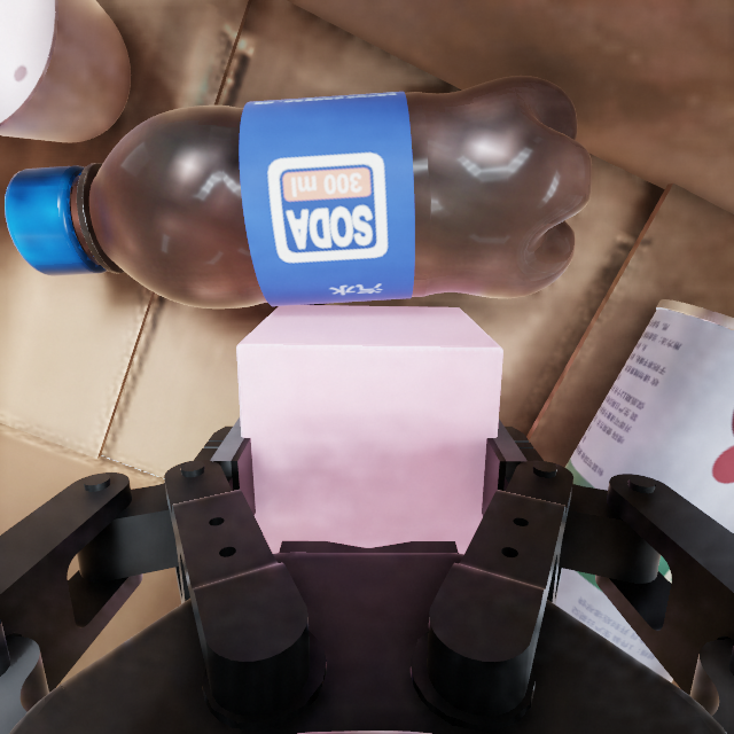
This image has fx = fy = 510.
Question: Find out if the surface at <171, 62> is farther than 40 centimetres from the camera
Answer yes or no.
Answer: No.

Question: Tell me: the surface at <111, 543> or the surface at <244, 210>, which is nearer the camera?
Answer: Closer: the surface at <111, 543>

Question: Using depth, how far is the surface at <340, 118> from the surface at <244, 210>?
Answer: I get 3.3 centimetres.

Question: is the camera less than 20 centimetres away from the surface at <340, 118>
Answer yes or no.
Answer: Yes.

